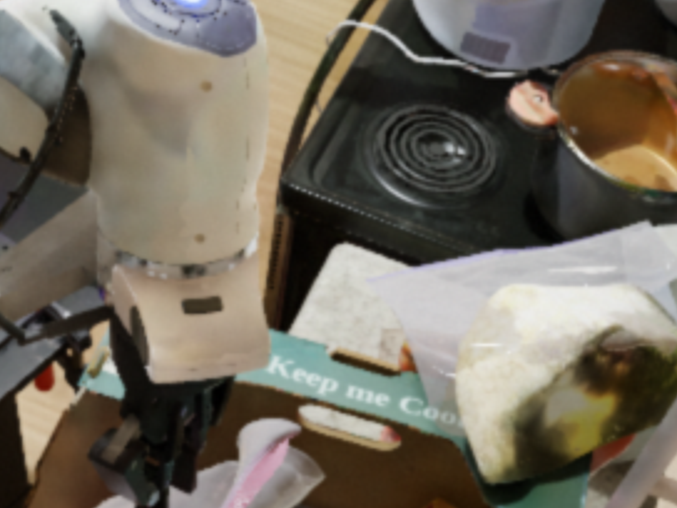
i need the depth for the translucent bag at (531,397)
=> 89.2 cm
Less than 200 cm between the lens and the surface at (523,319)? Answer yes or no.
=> yes
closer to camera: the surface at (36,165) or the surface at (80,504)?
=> the surface at (36,165)
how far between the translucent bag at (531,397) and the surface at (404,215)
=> 55.0 cm
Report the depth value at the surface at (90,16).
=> 58.7 cm
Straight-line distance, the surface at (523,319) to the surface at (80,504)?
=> 42.2 cm
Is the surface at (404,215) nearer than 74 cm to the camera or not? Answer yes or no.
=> no
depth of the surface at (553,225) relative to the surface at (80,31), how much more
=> 81.3 cm
